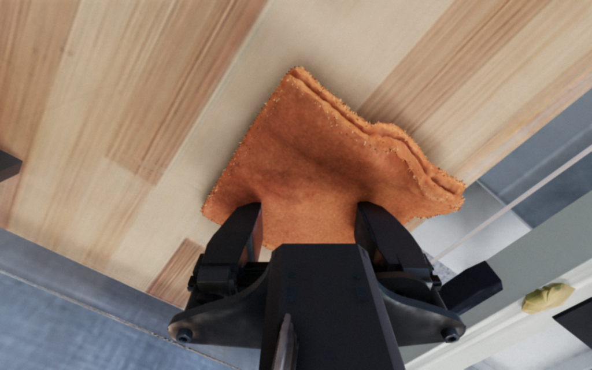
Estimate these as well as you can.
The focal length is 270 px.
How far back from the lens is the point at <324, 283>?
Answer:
0.066 meters
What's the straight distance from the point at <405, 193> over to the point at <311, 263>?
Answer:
0.083 meters
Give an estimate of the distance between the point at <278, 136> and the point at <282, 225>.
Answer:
0.053 meters
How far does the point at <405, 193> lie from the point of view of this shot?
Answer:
0.135 meters
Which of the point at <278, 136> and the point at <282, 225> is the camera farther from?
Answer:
The point at <282, 225>
